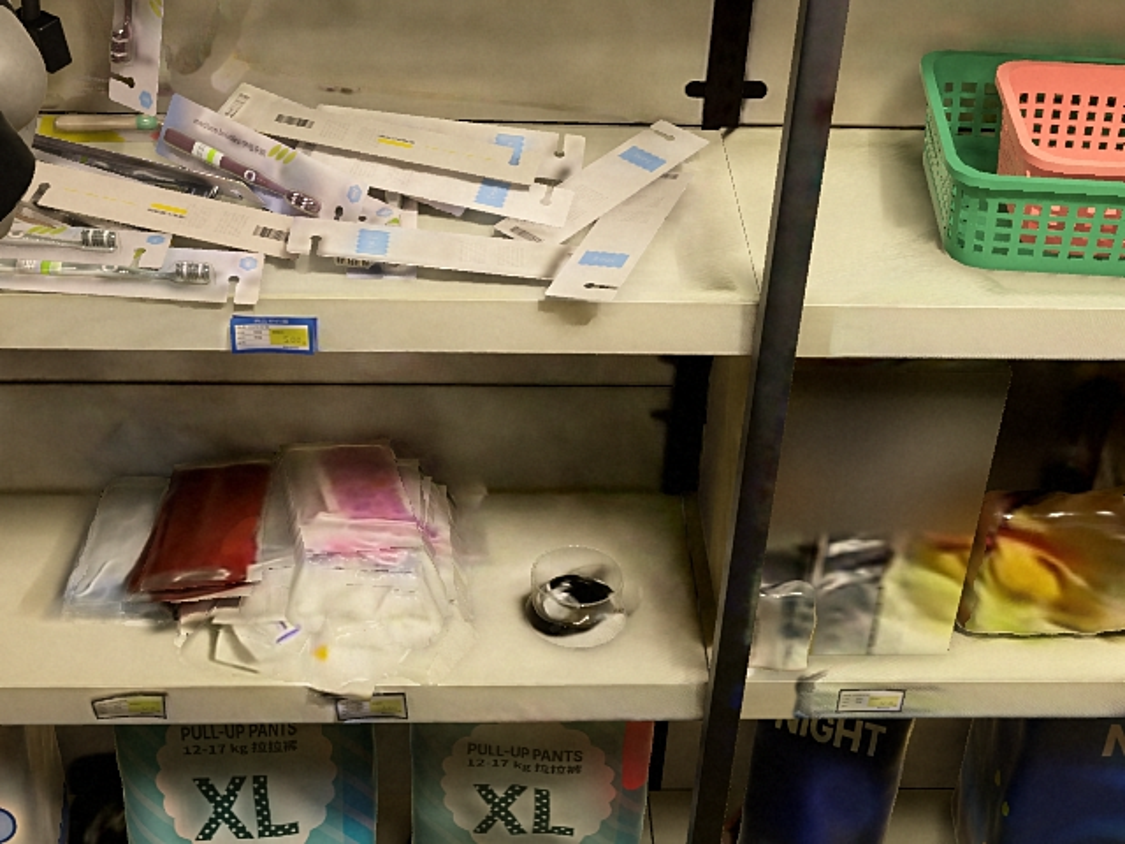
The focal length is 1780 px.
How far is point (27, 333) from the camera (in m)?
1.395
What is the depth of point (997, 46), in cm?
162.4
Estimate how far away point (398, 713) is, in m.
1.675
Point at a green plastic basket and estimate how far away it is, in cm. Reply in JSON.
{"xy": [990, 243], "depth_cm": 145.3}
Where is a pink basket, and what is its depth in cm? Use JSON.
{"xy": [1092, 162], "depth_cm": 142.7}
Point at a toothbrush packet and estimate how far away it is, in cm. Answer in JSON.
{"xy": [515, 255], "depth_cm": 143.0}
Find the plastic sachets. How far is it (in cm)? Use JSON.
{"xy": [331, 651], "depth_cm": 165.1}
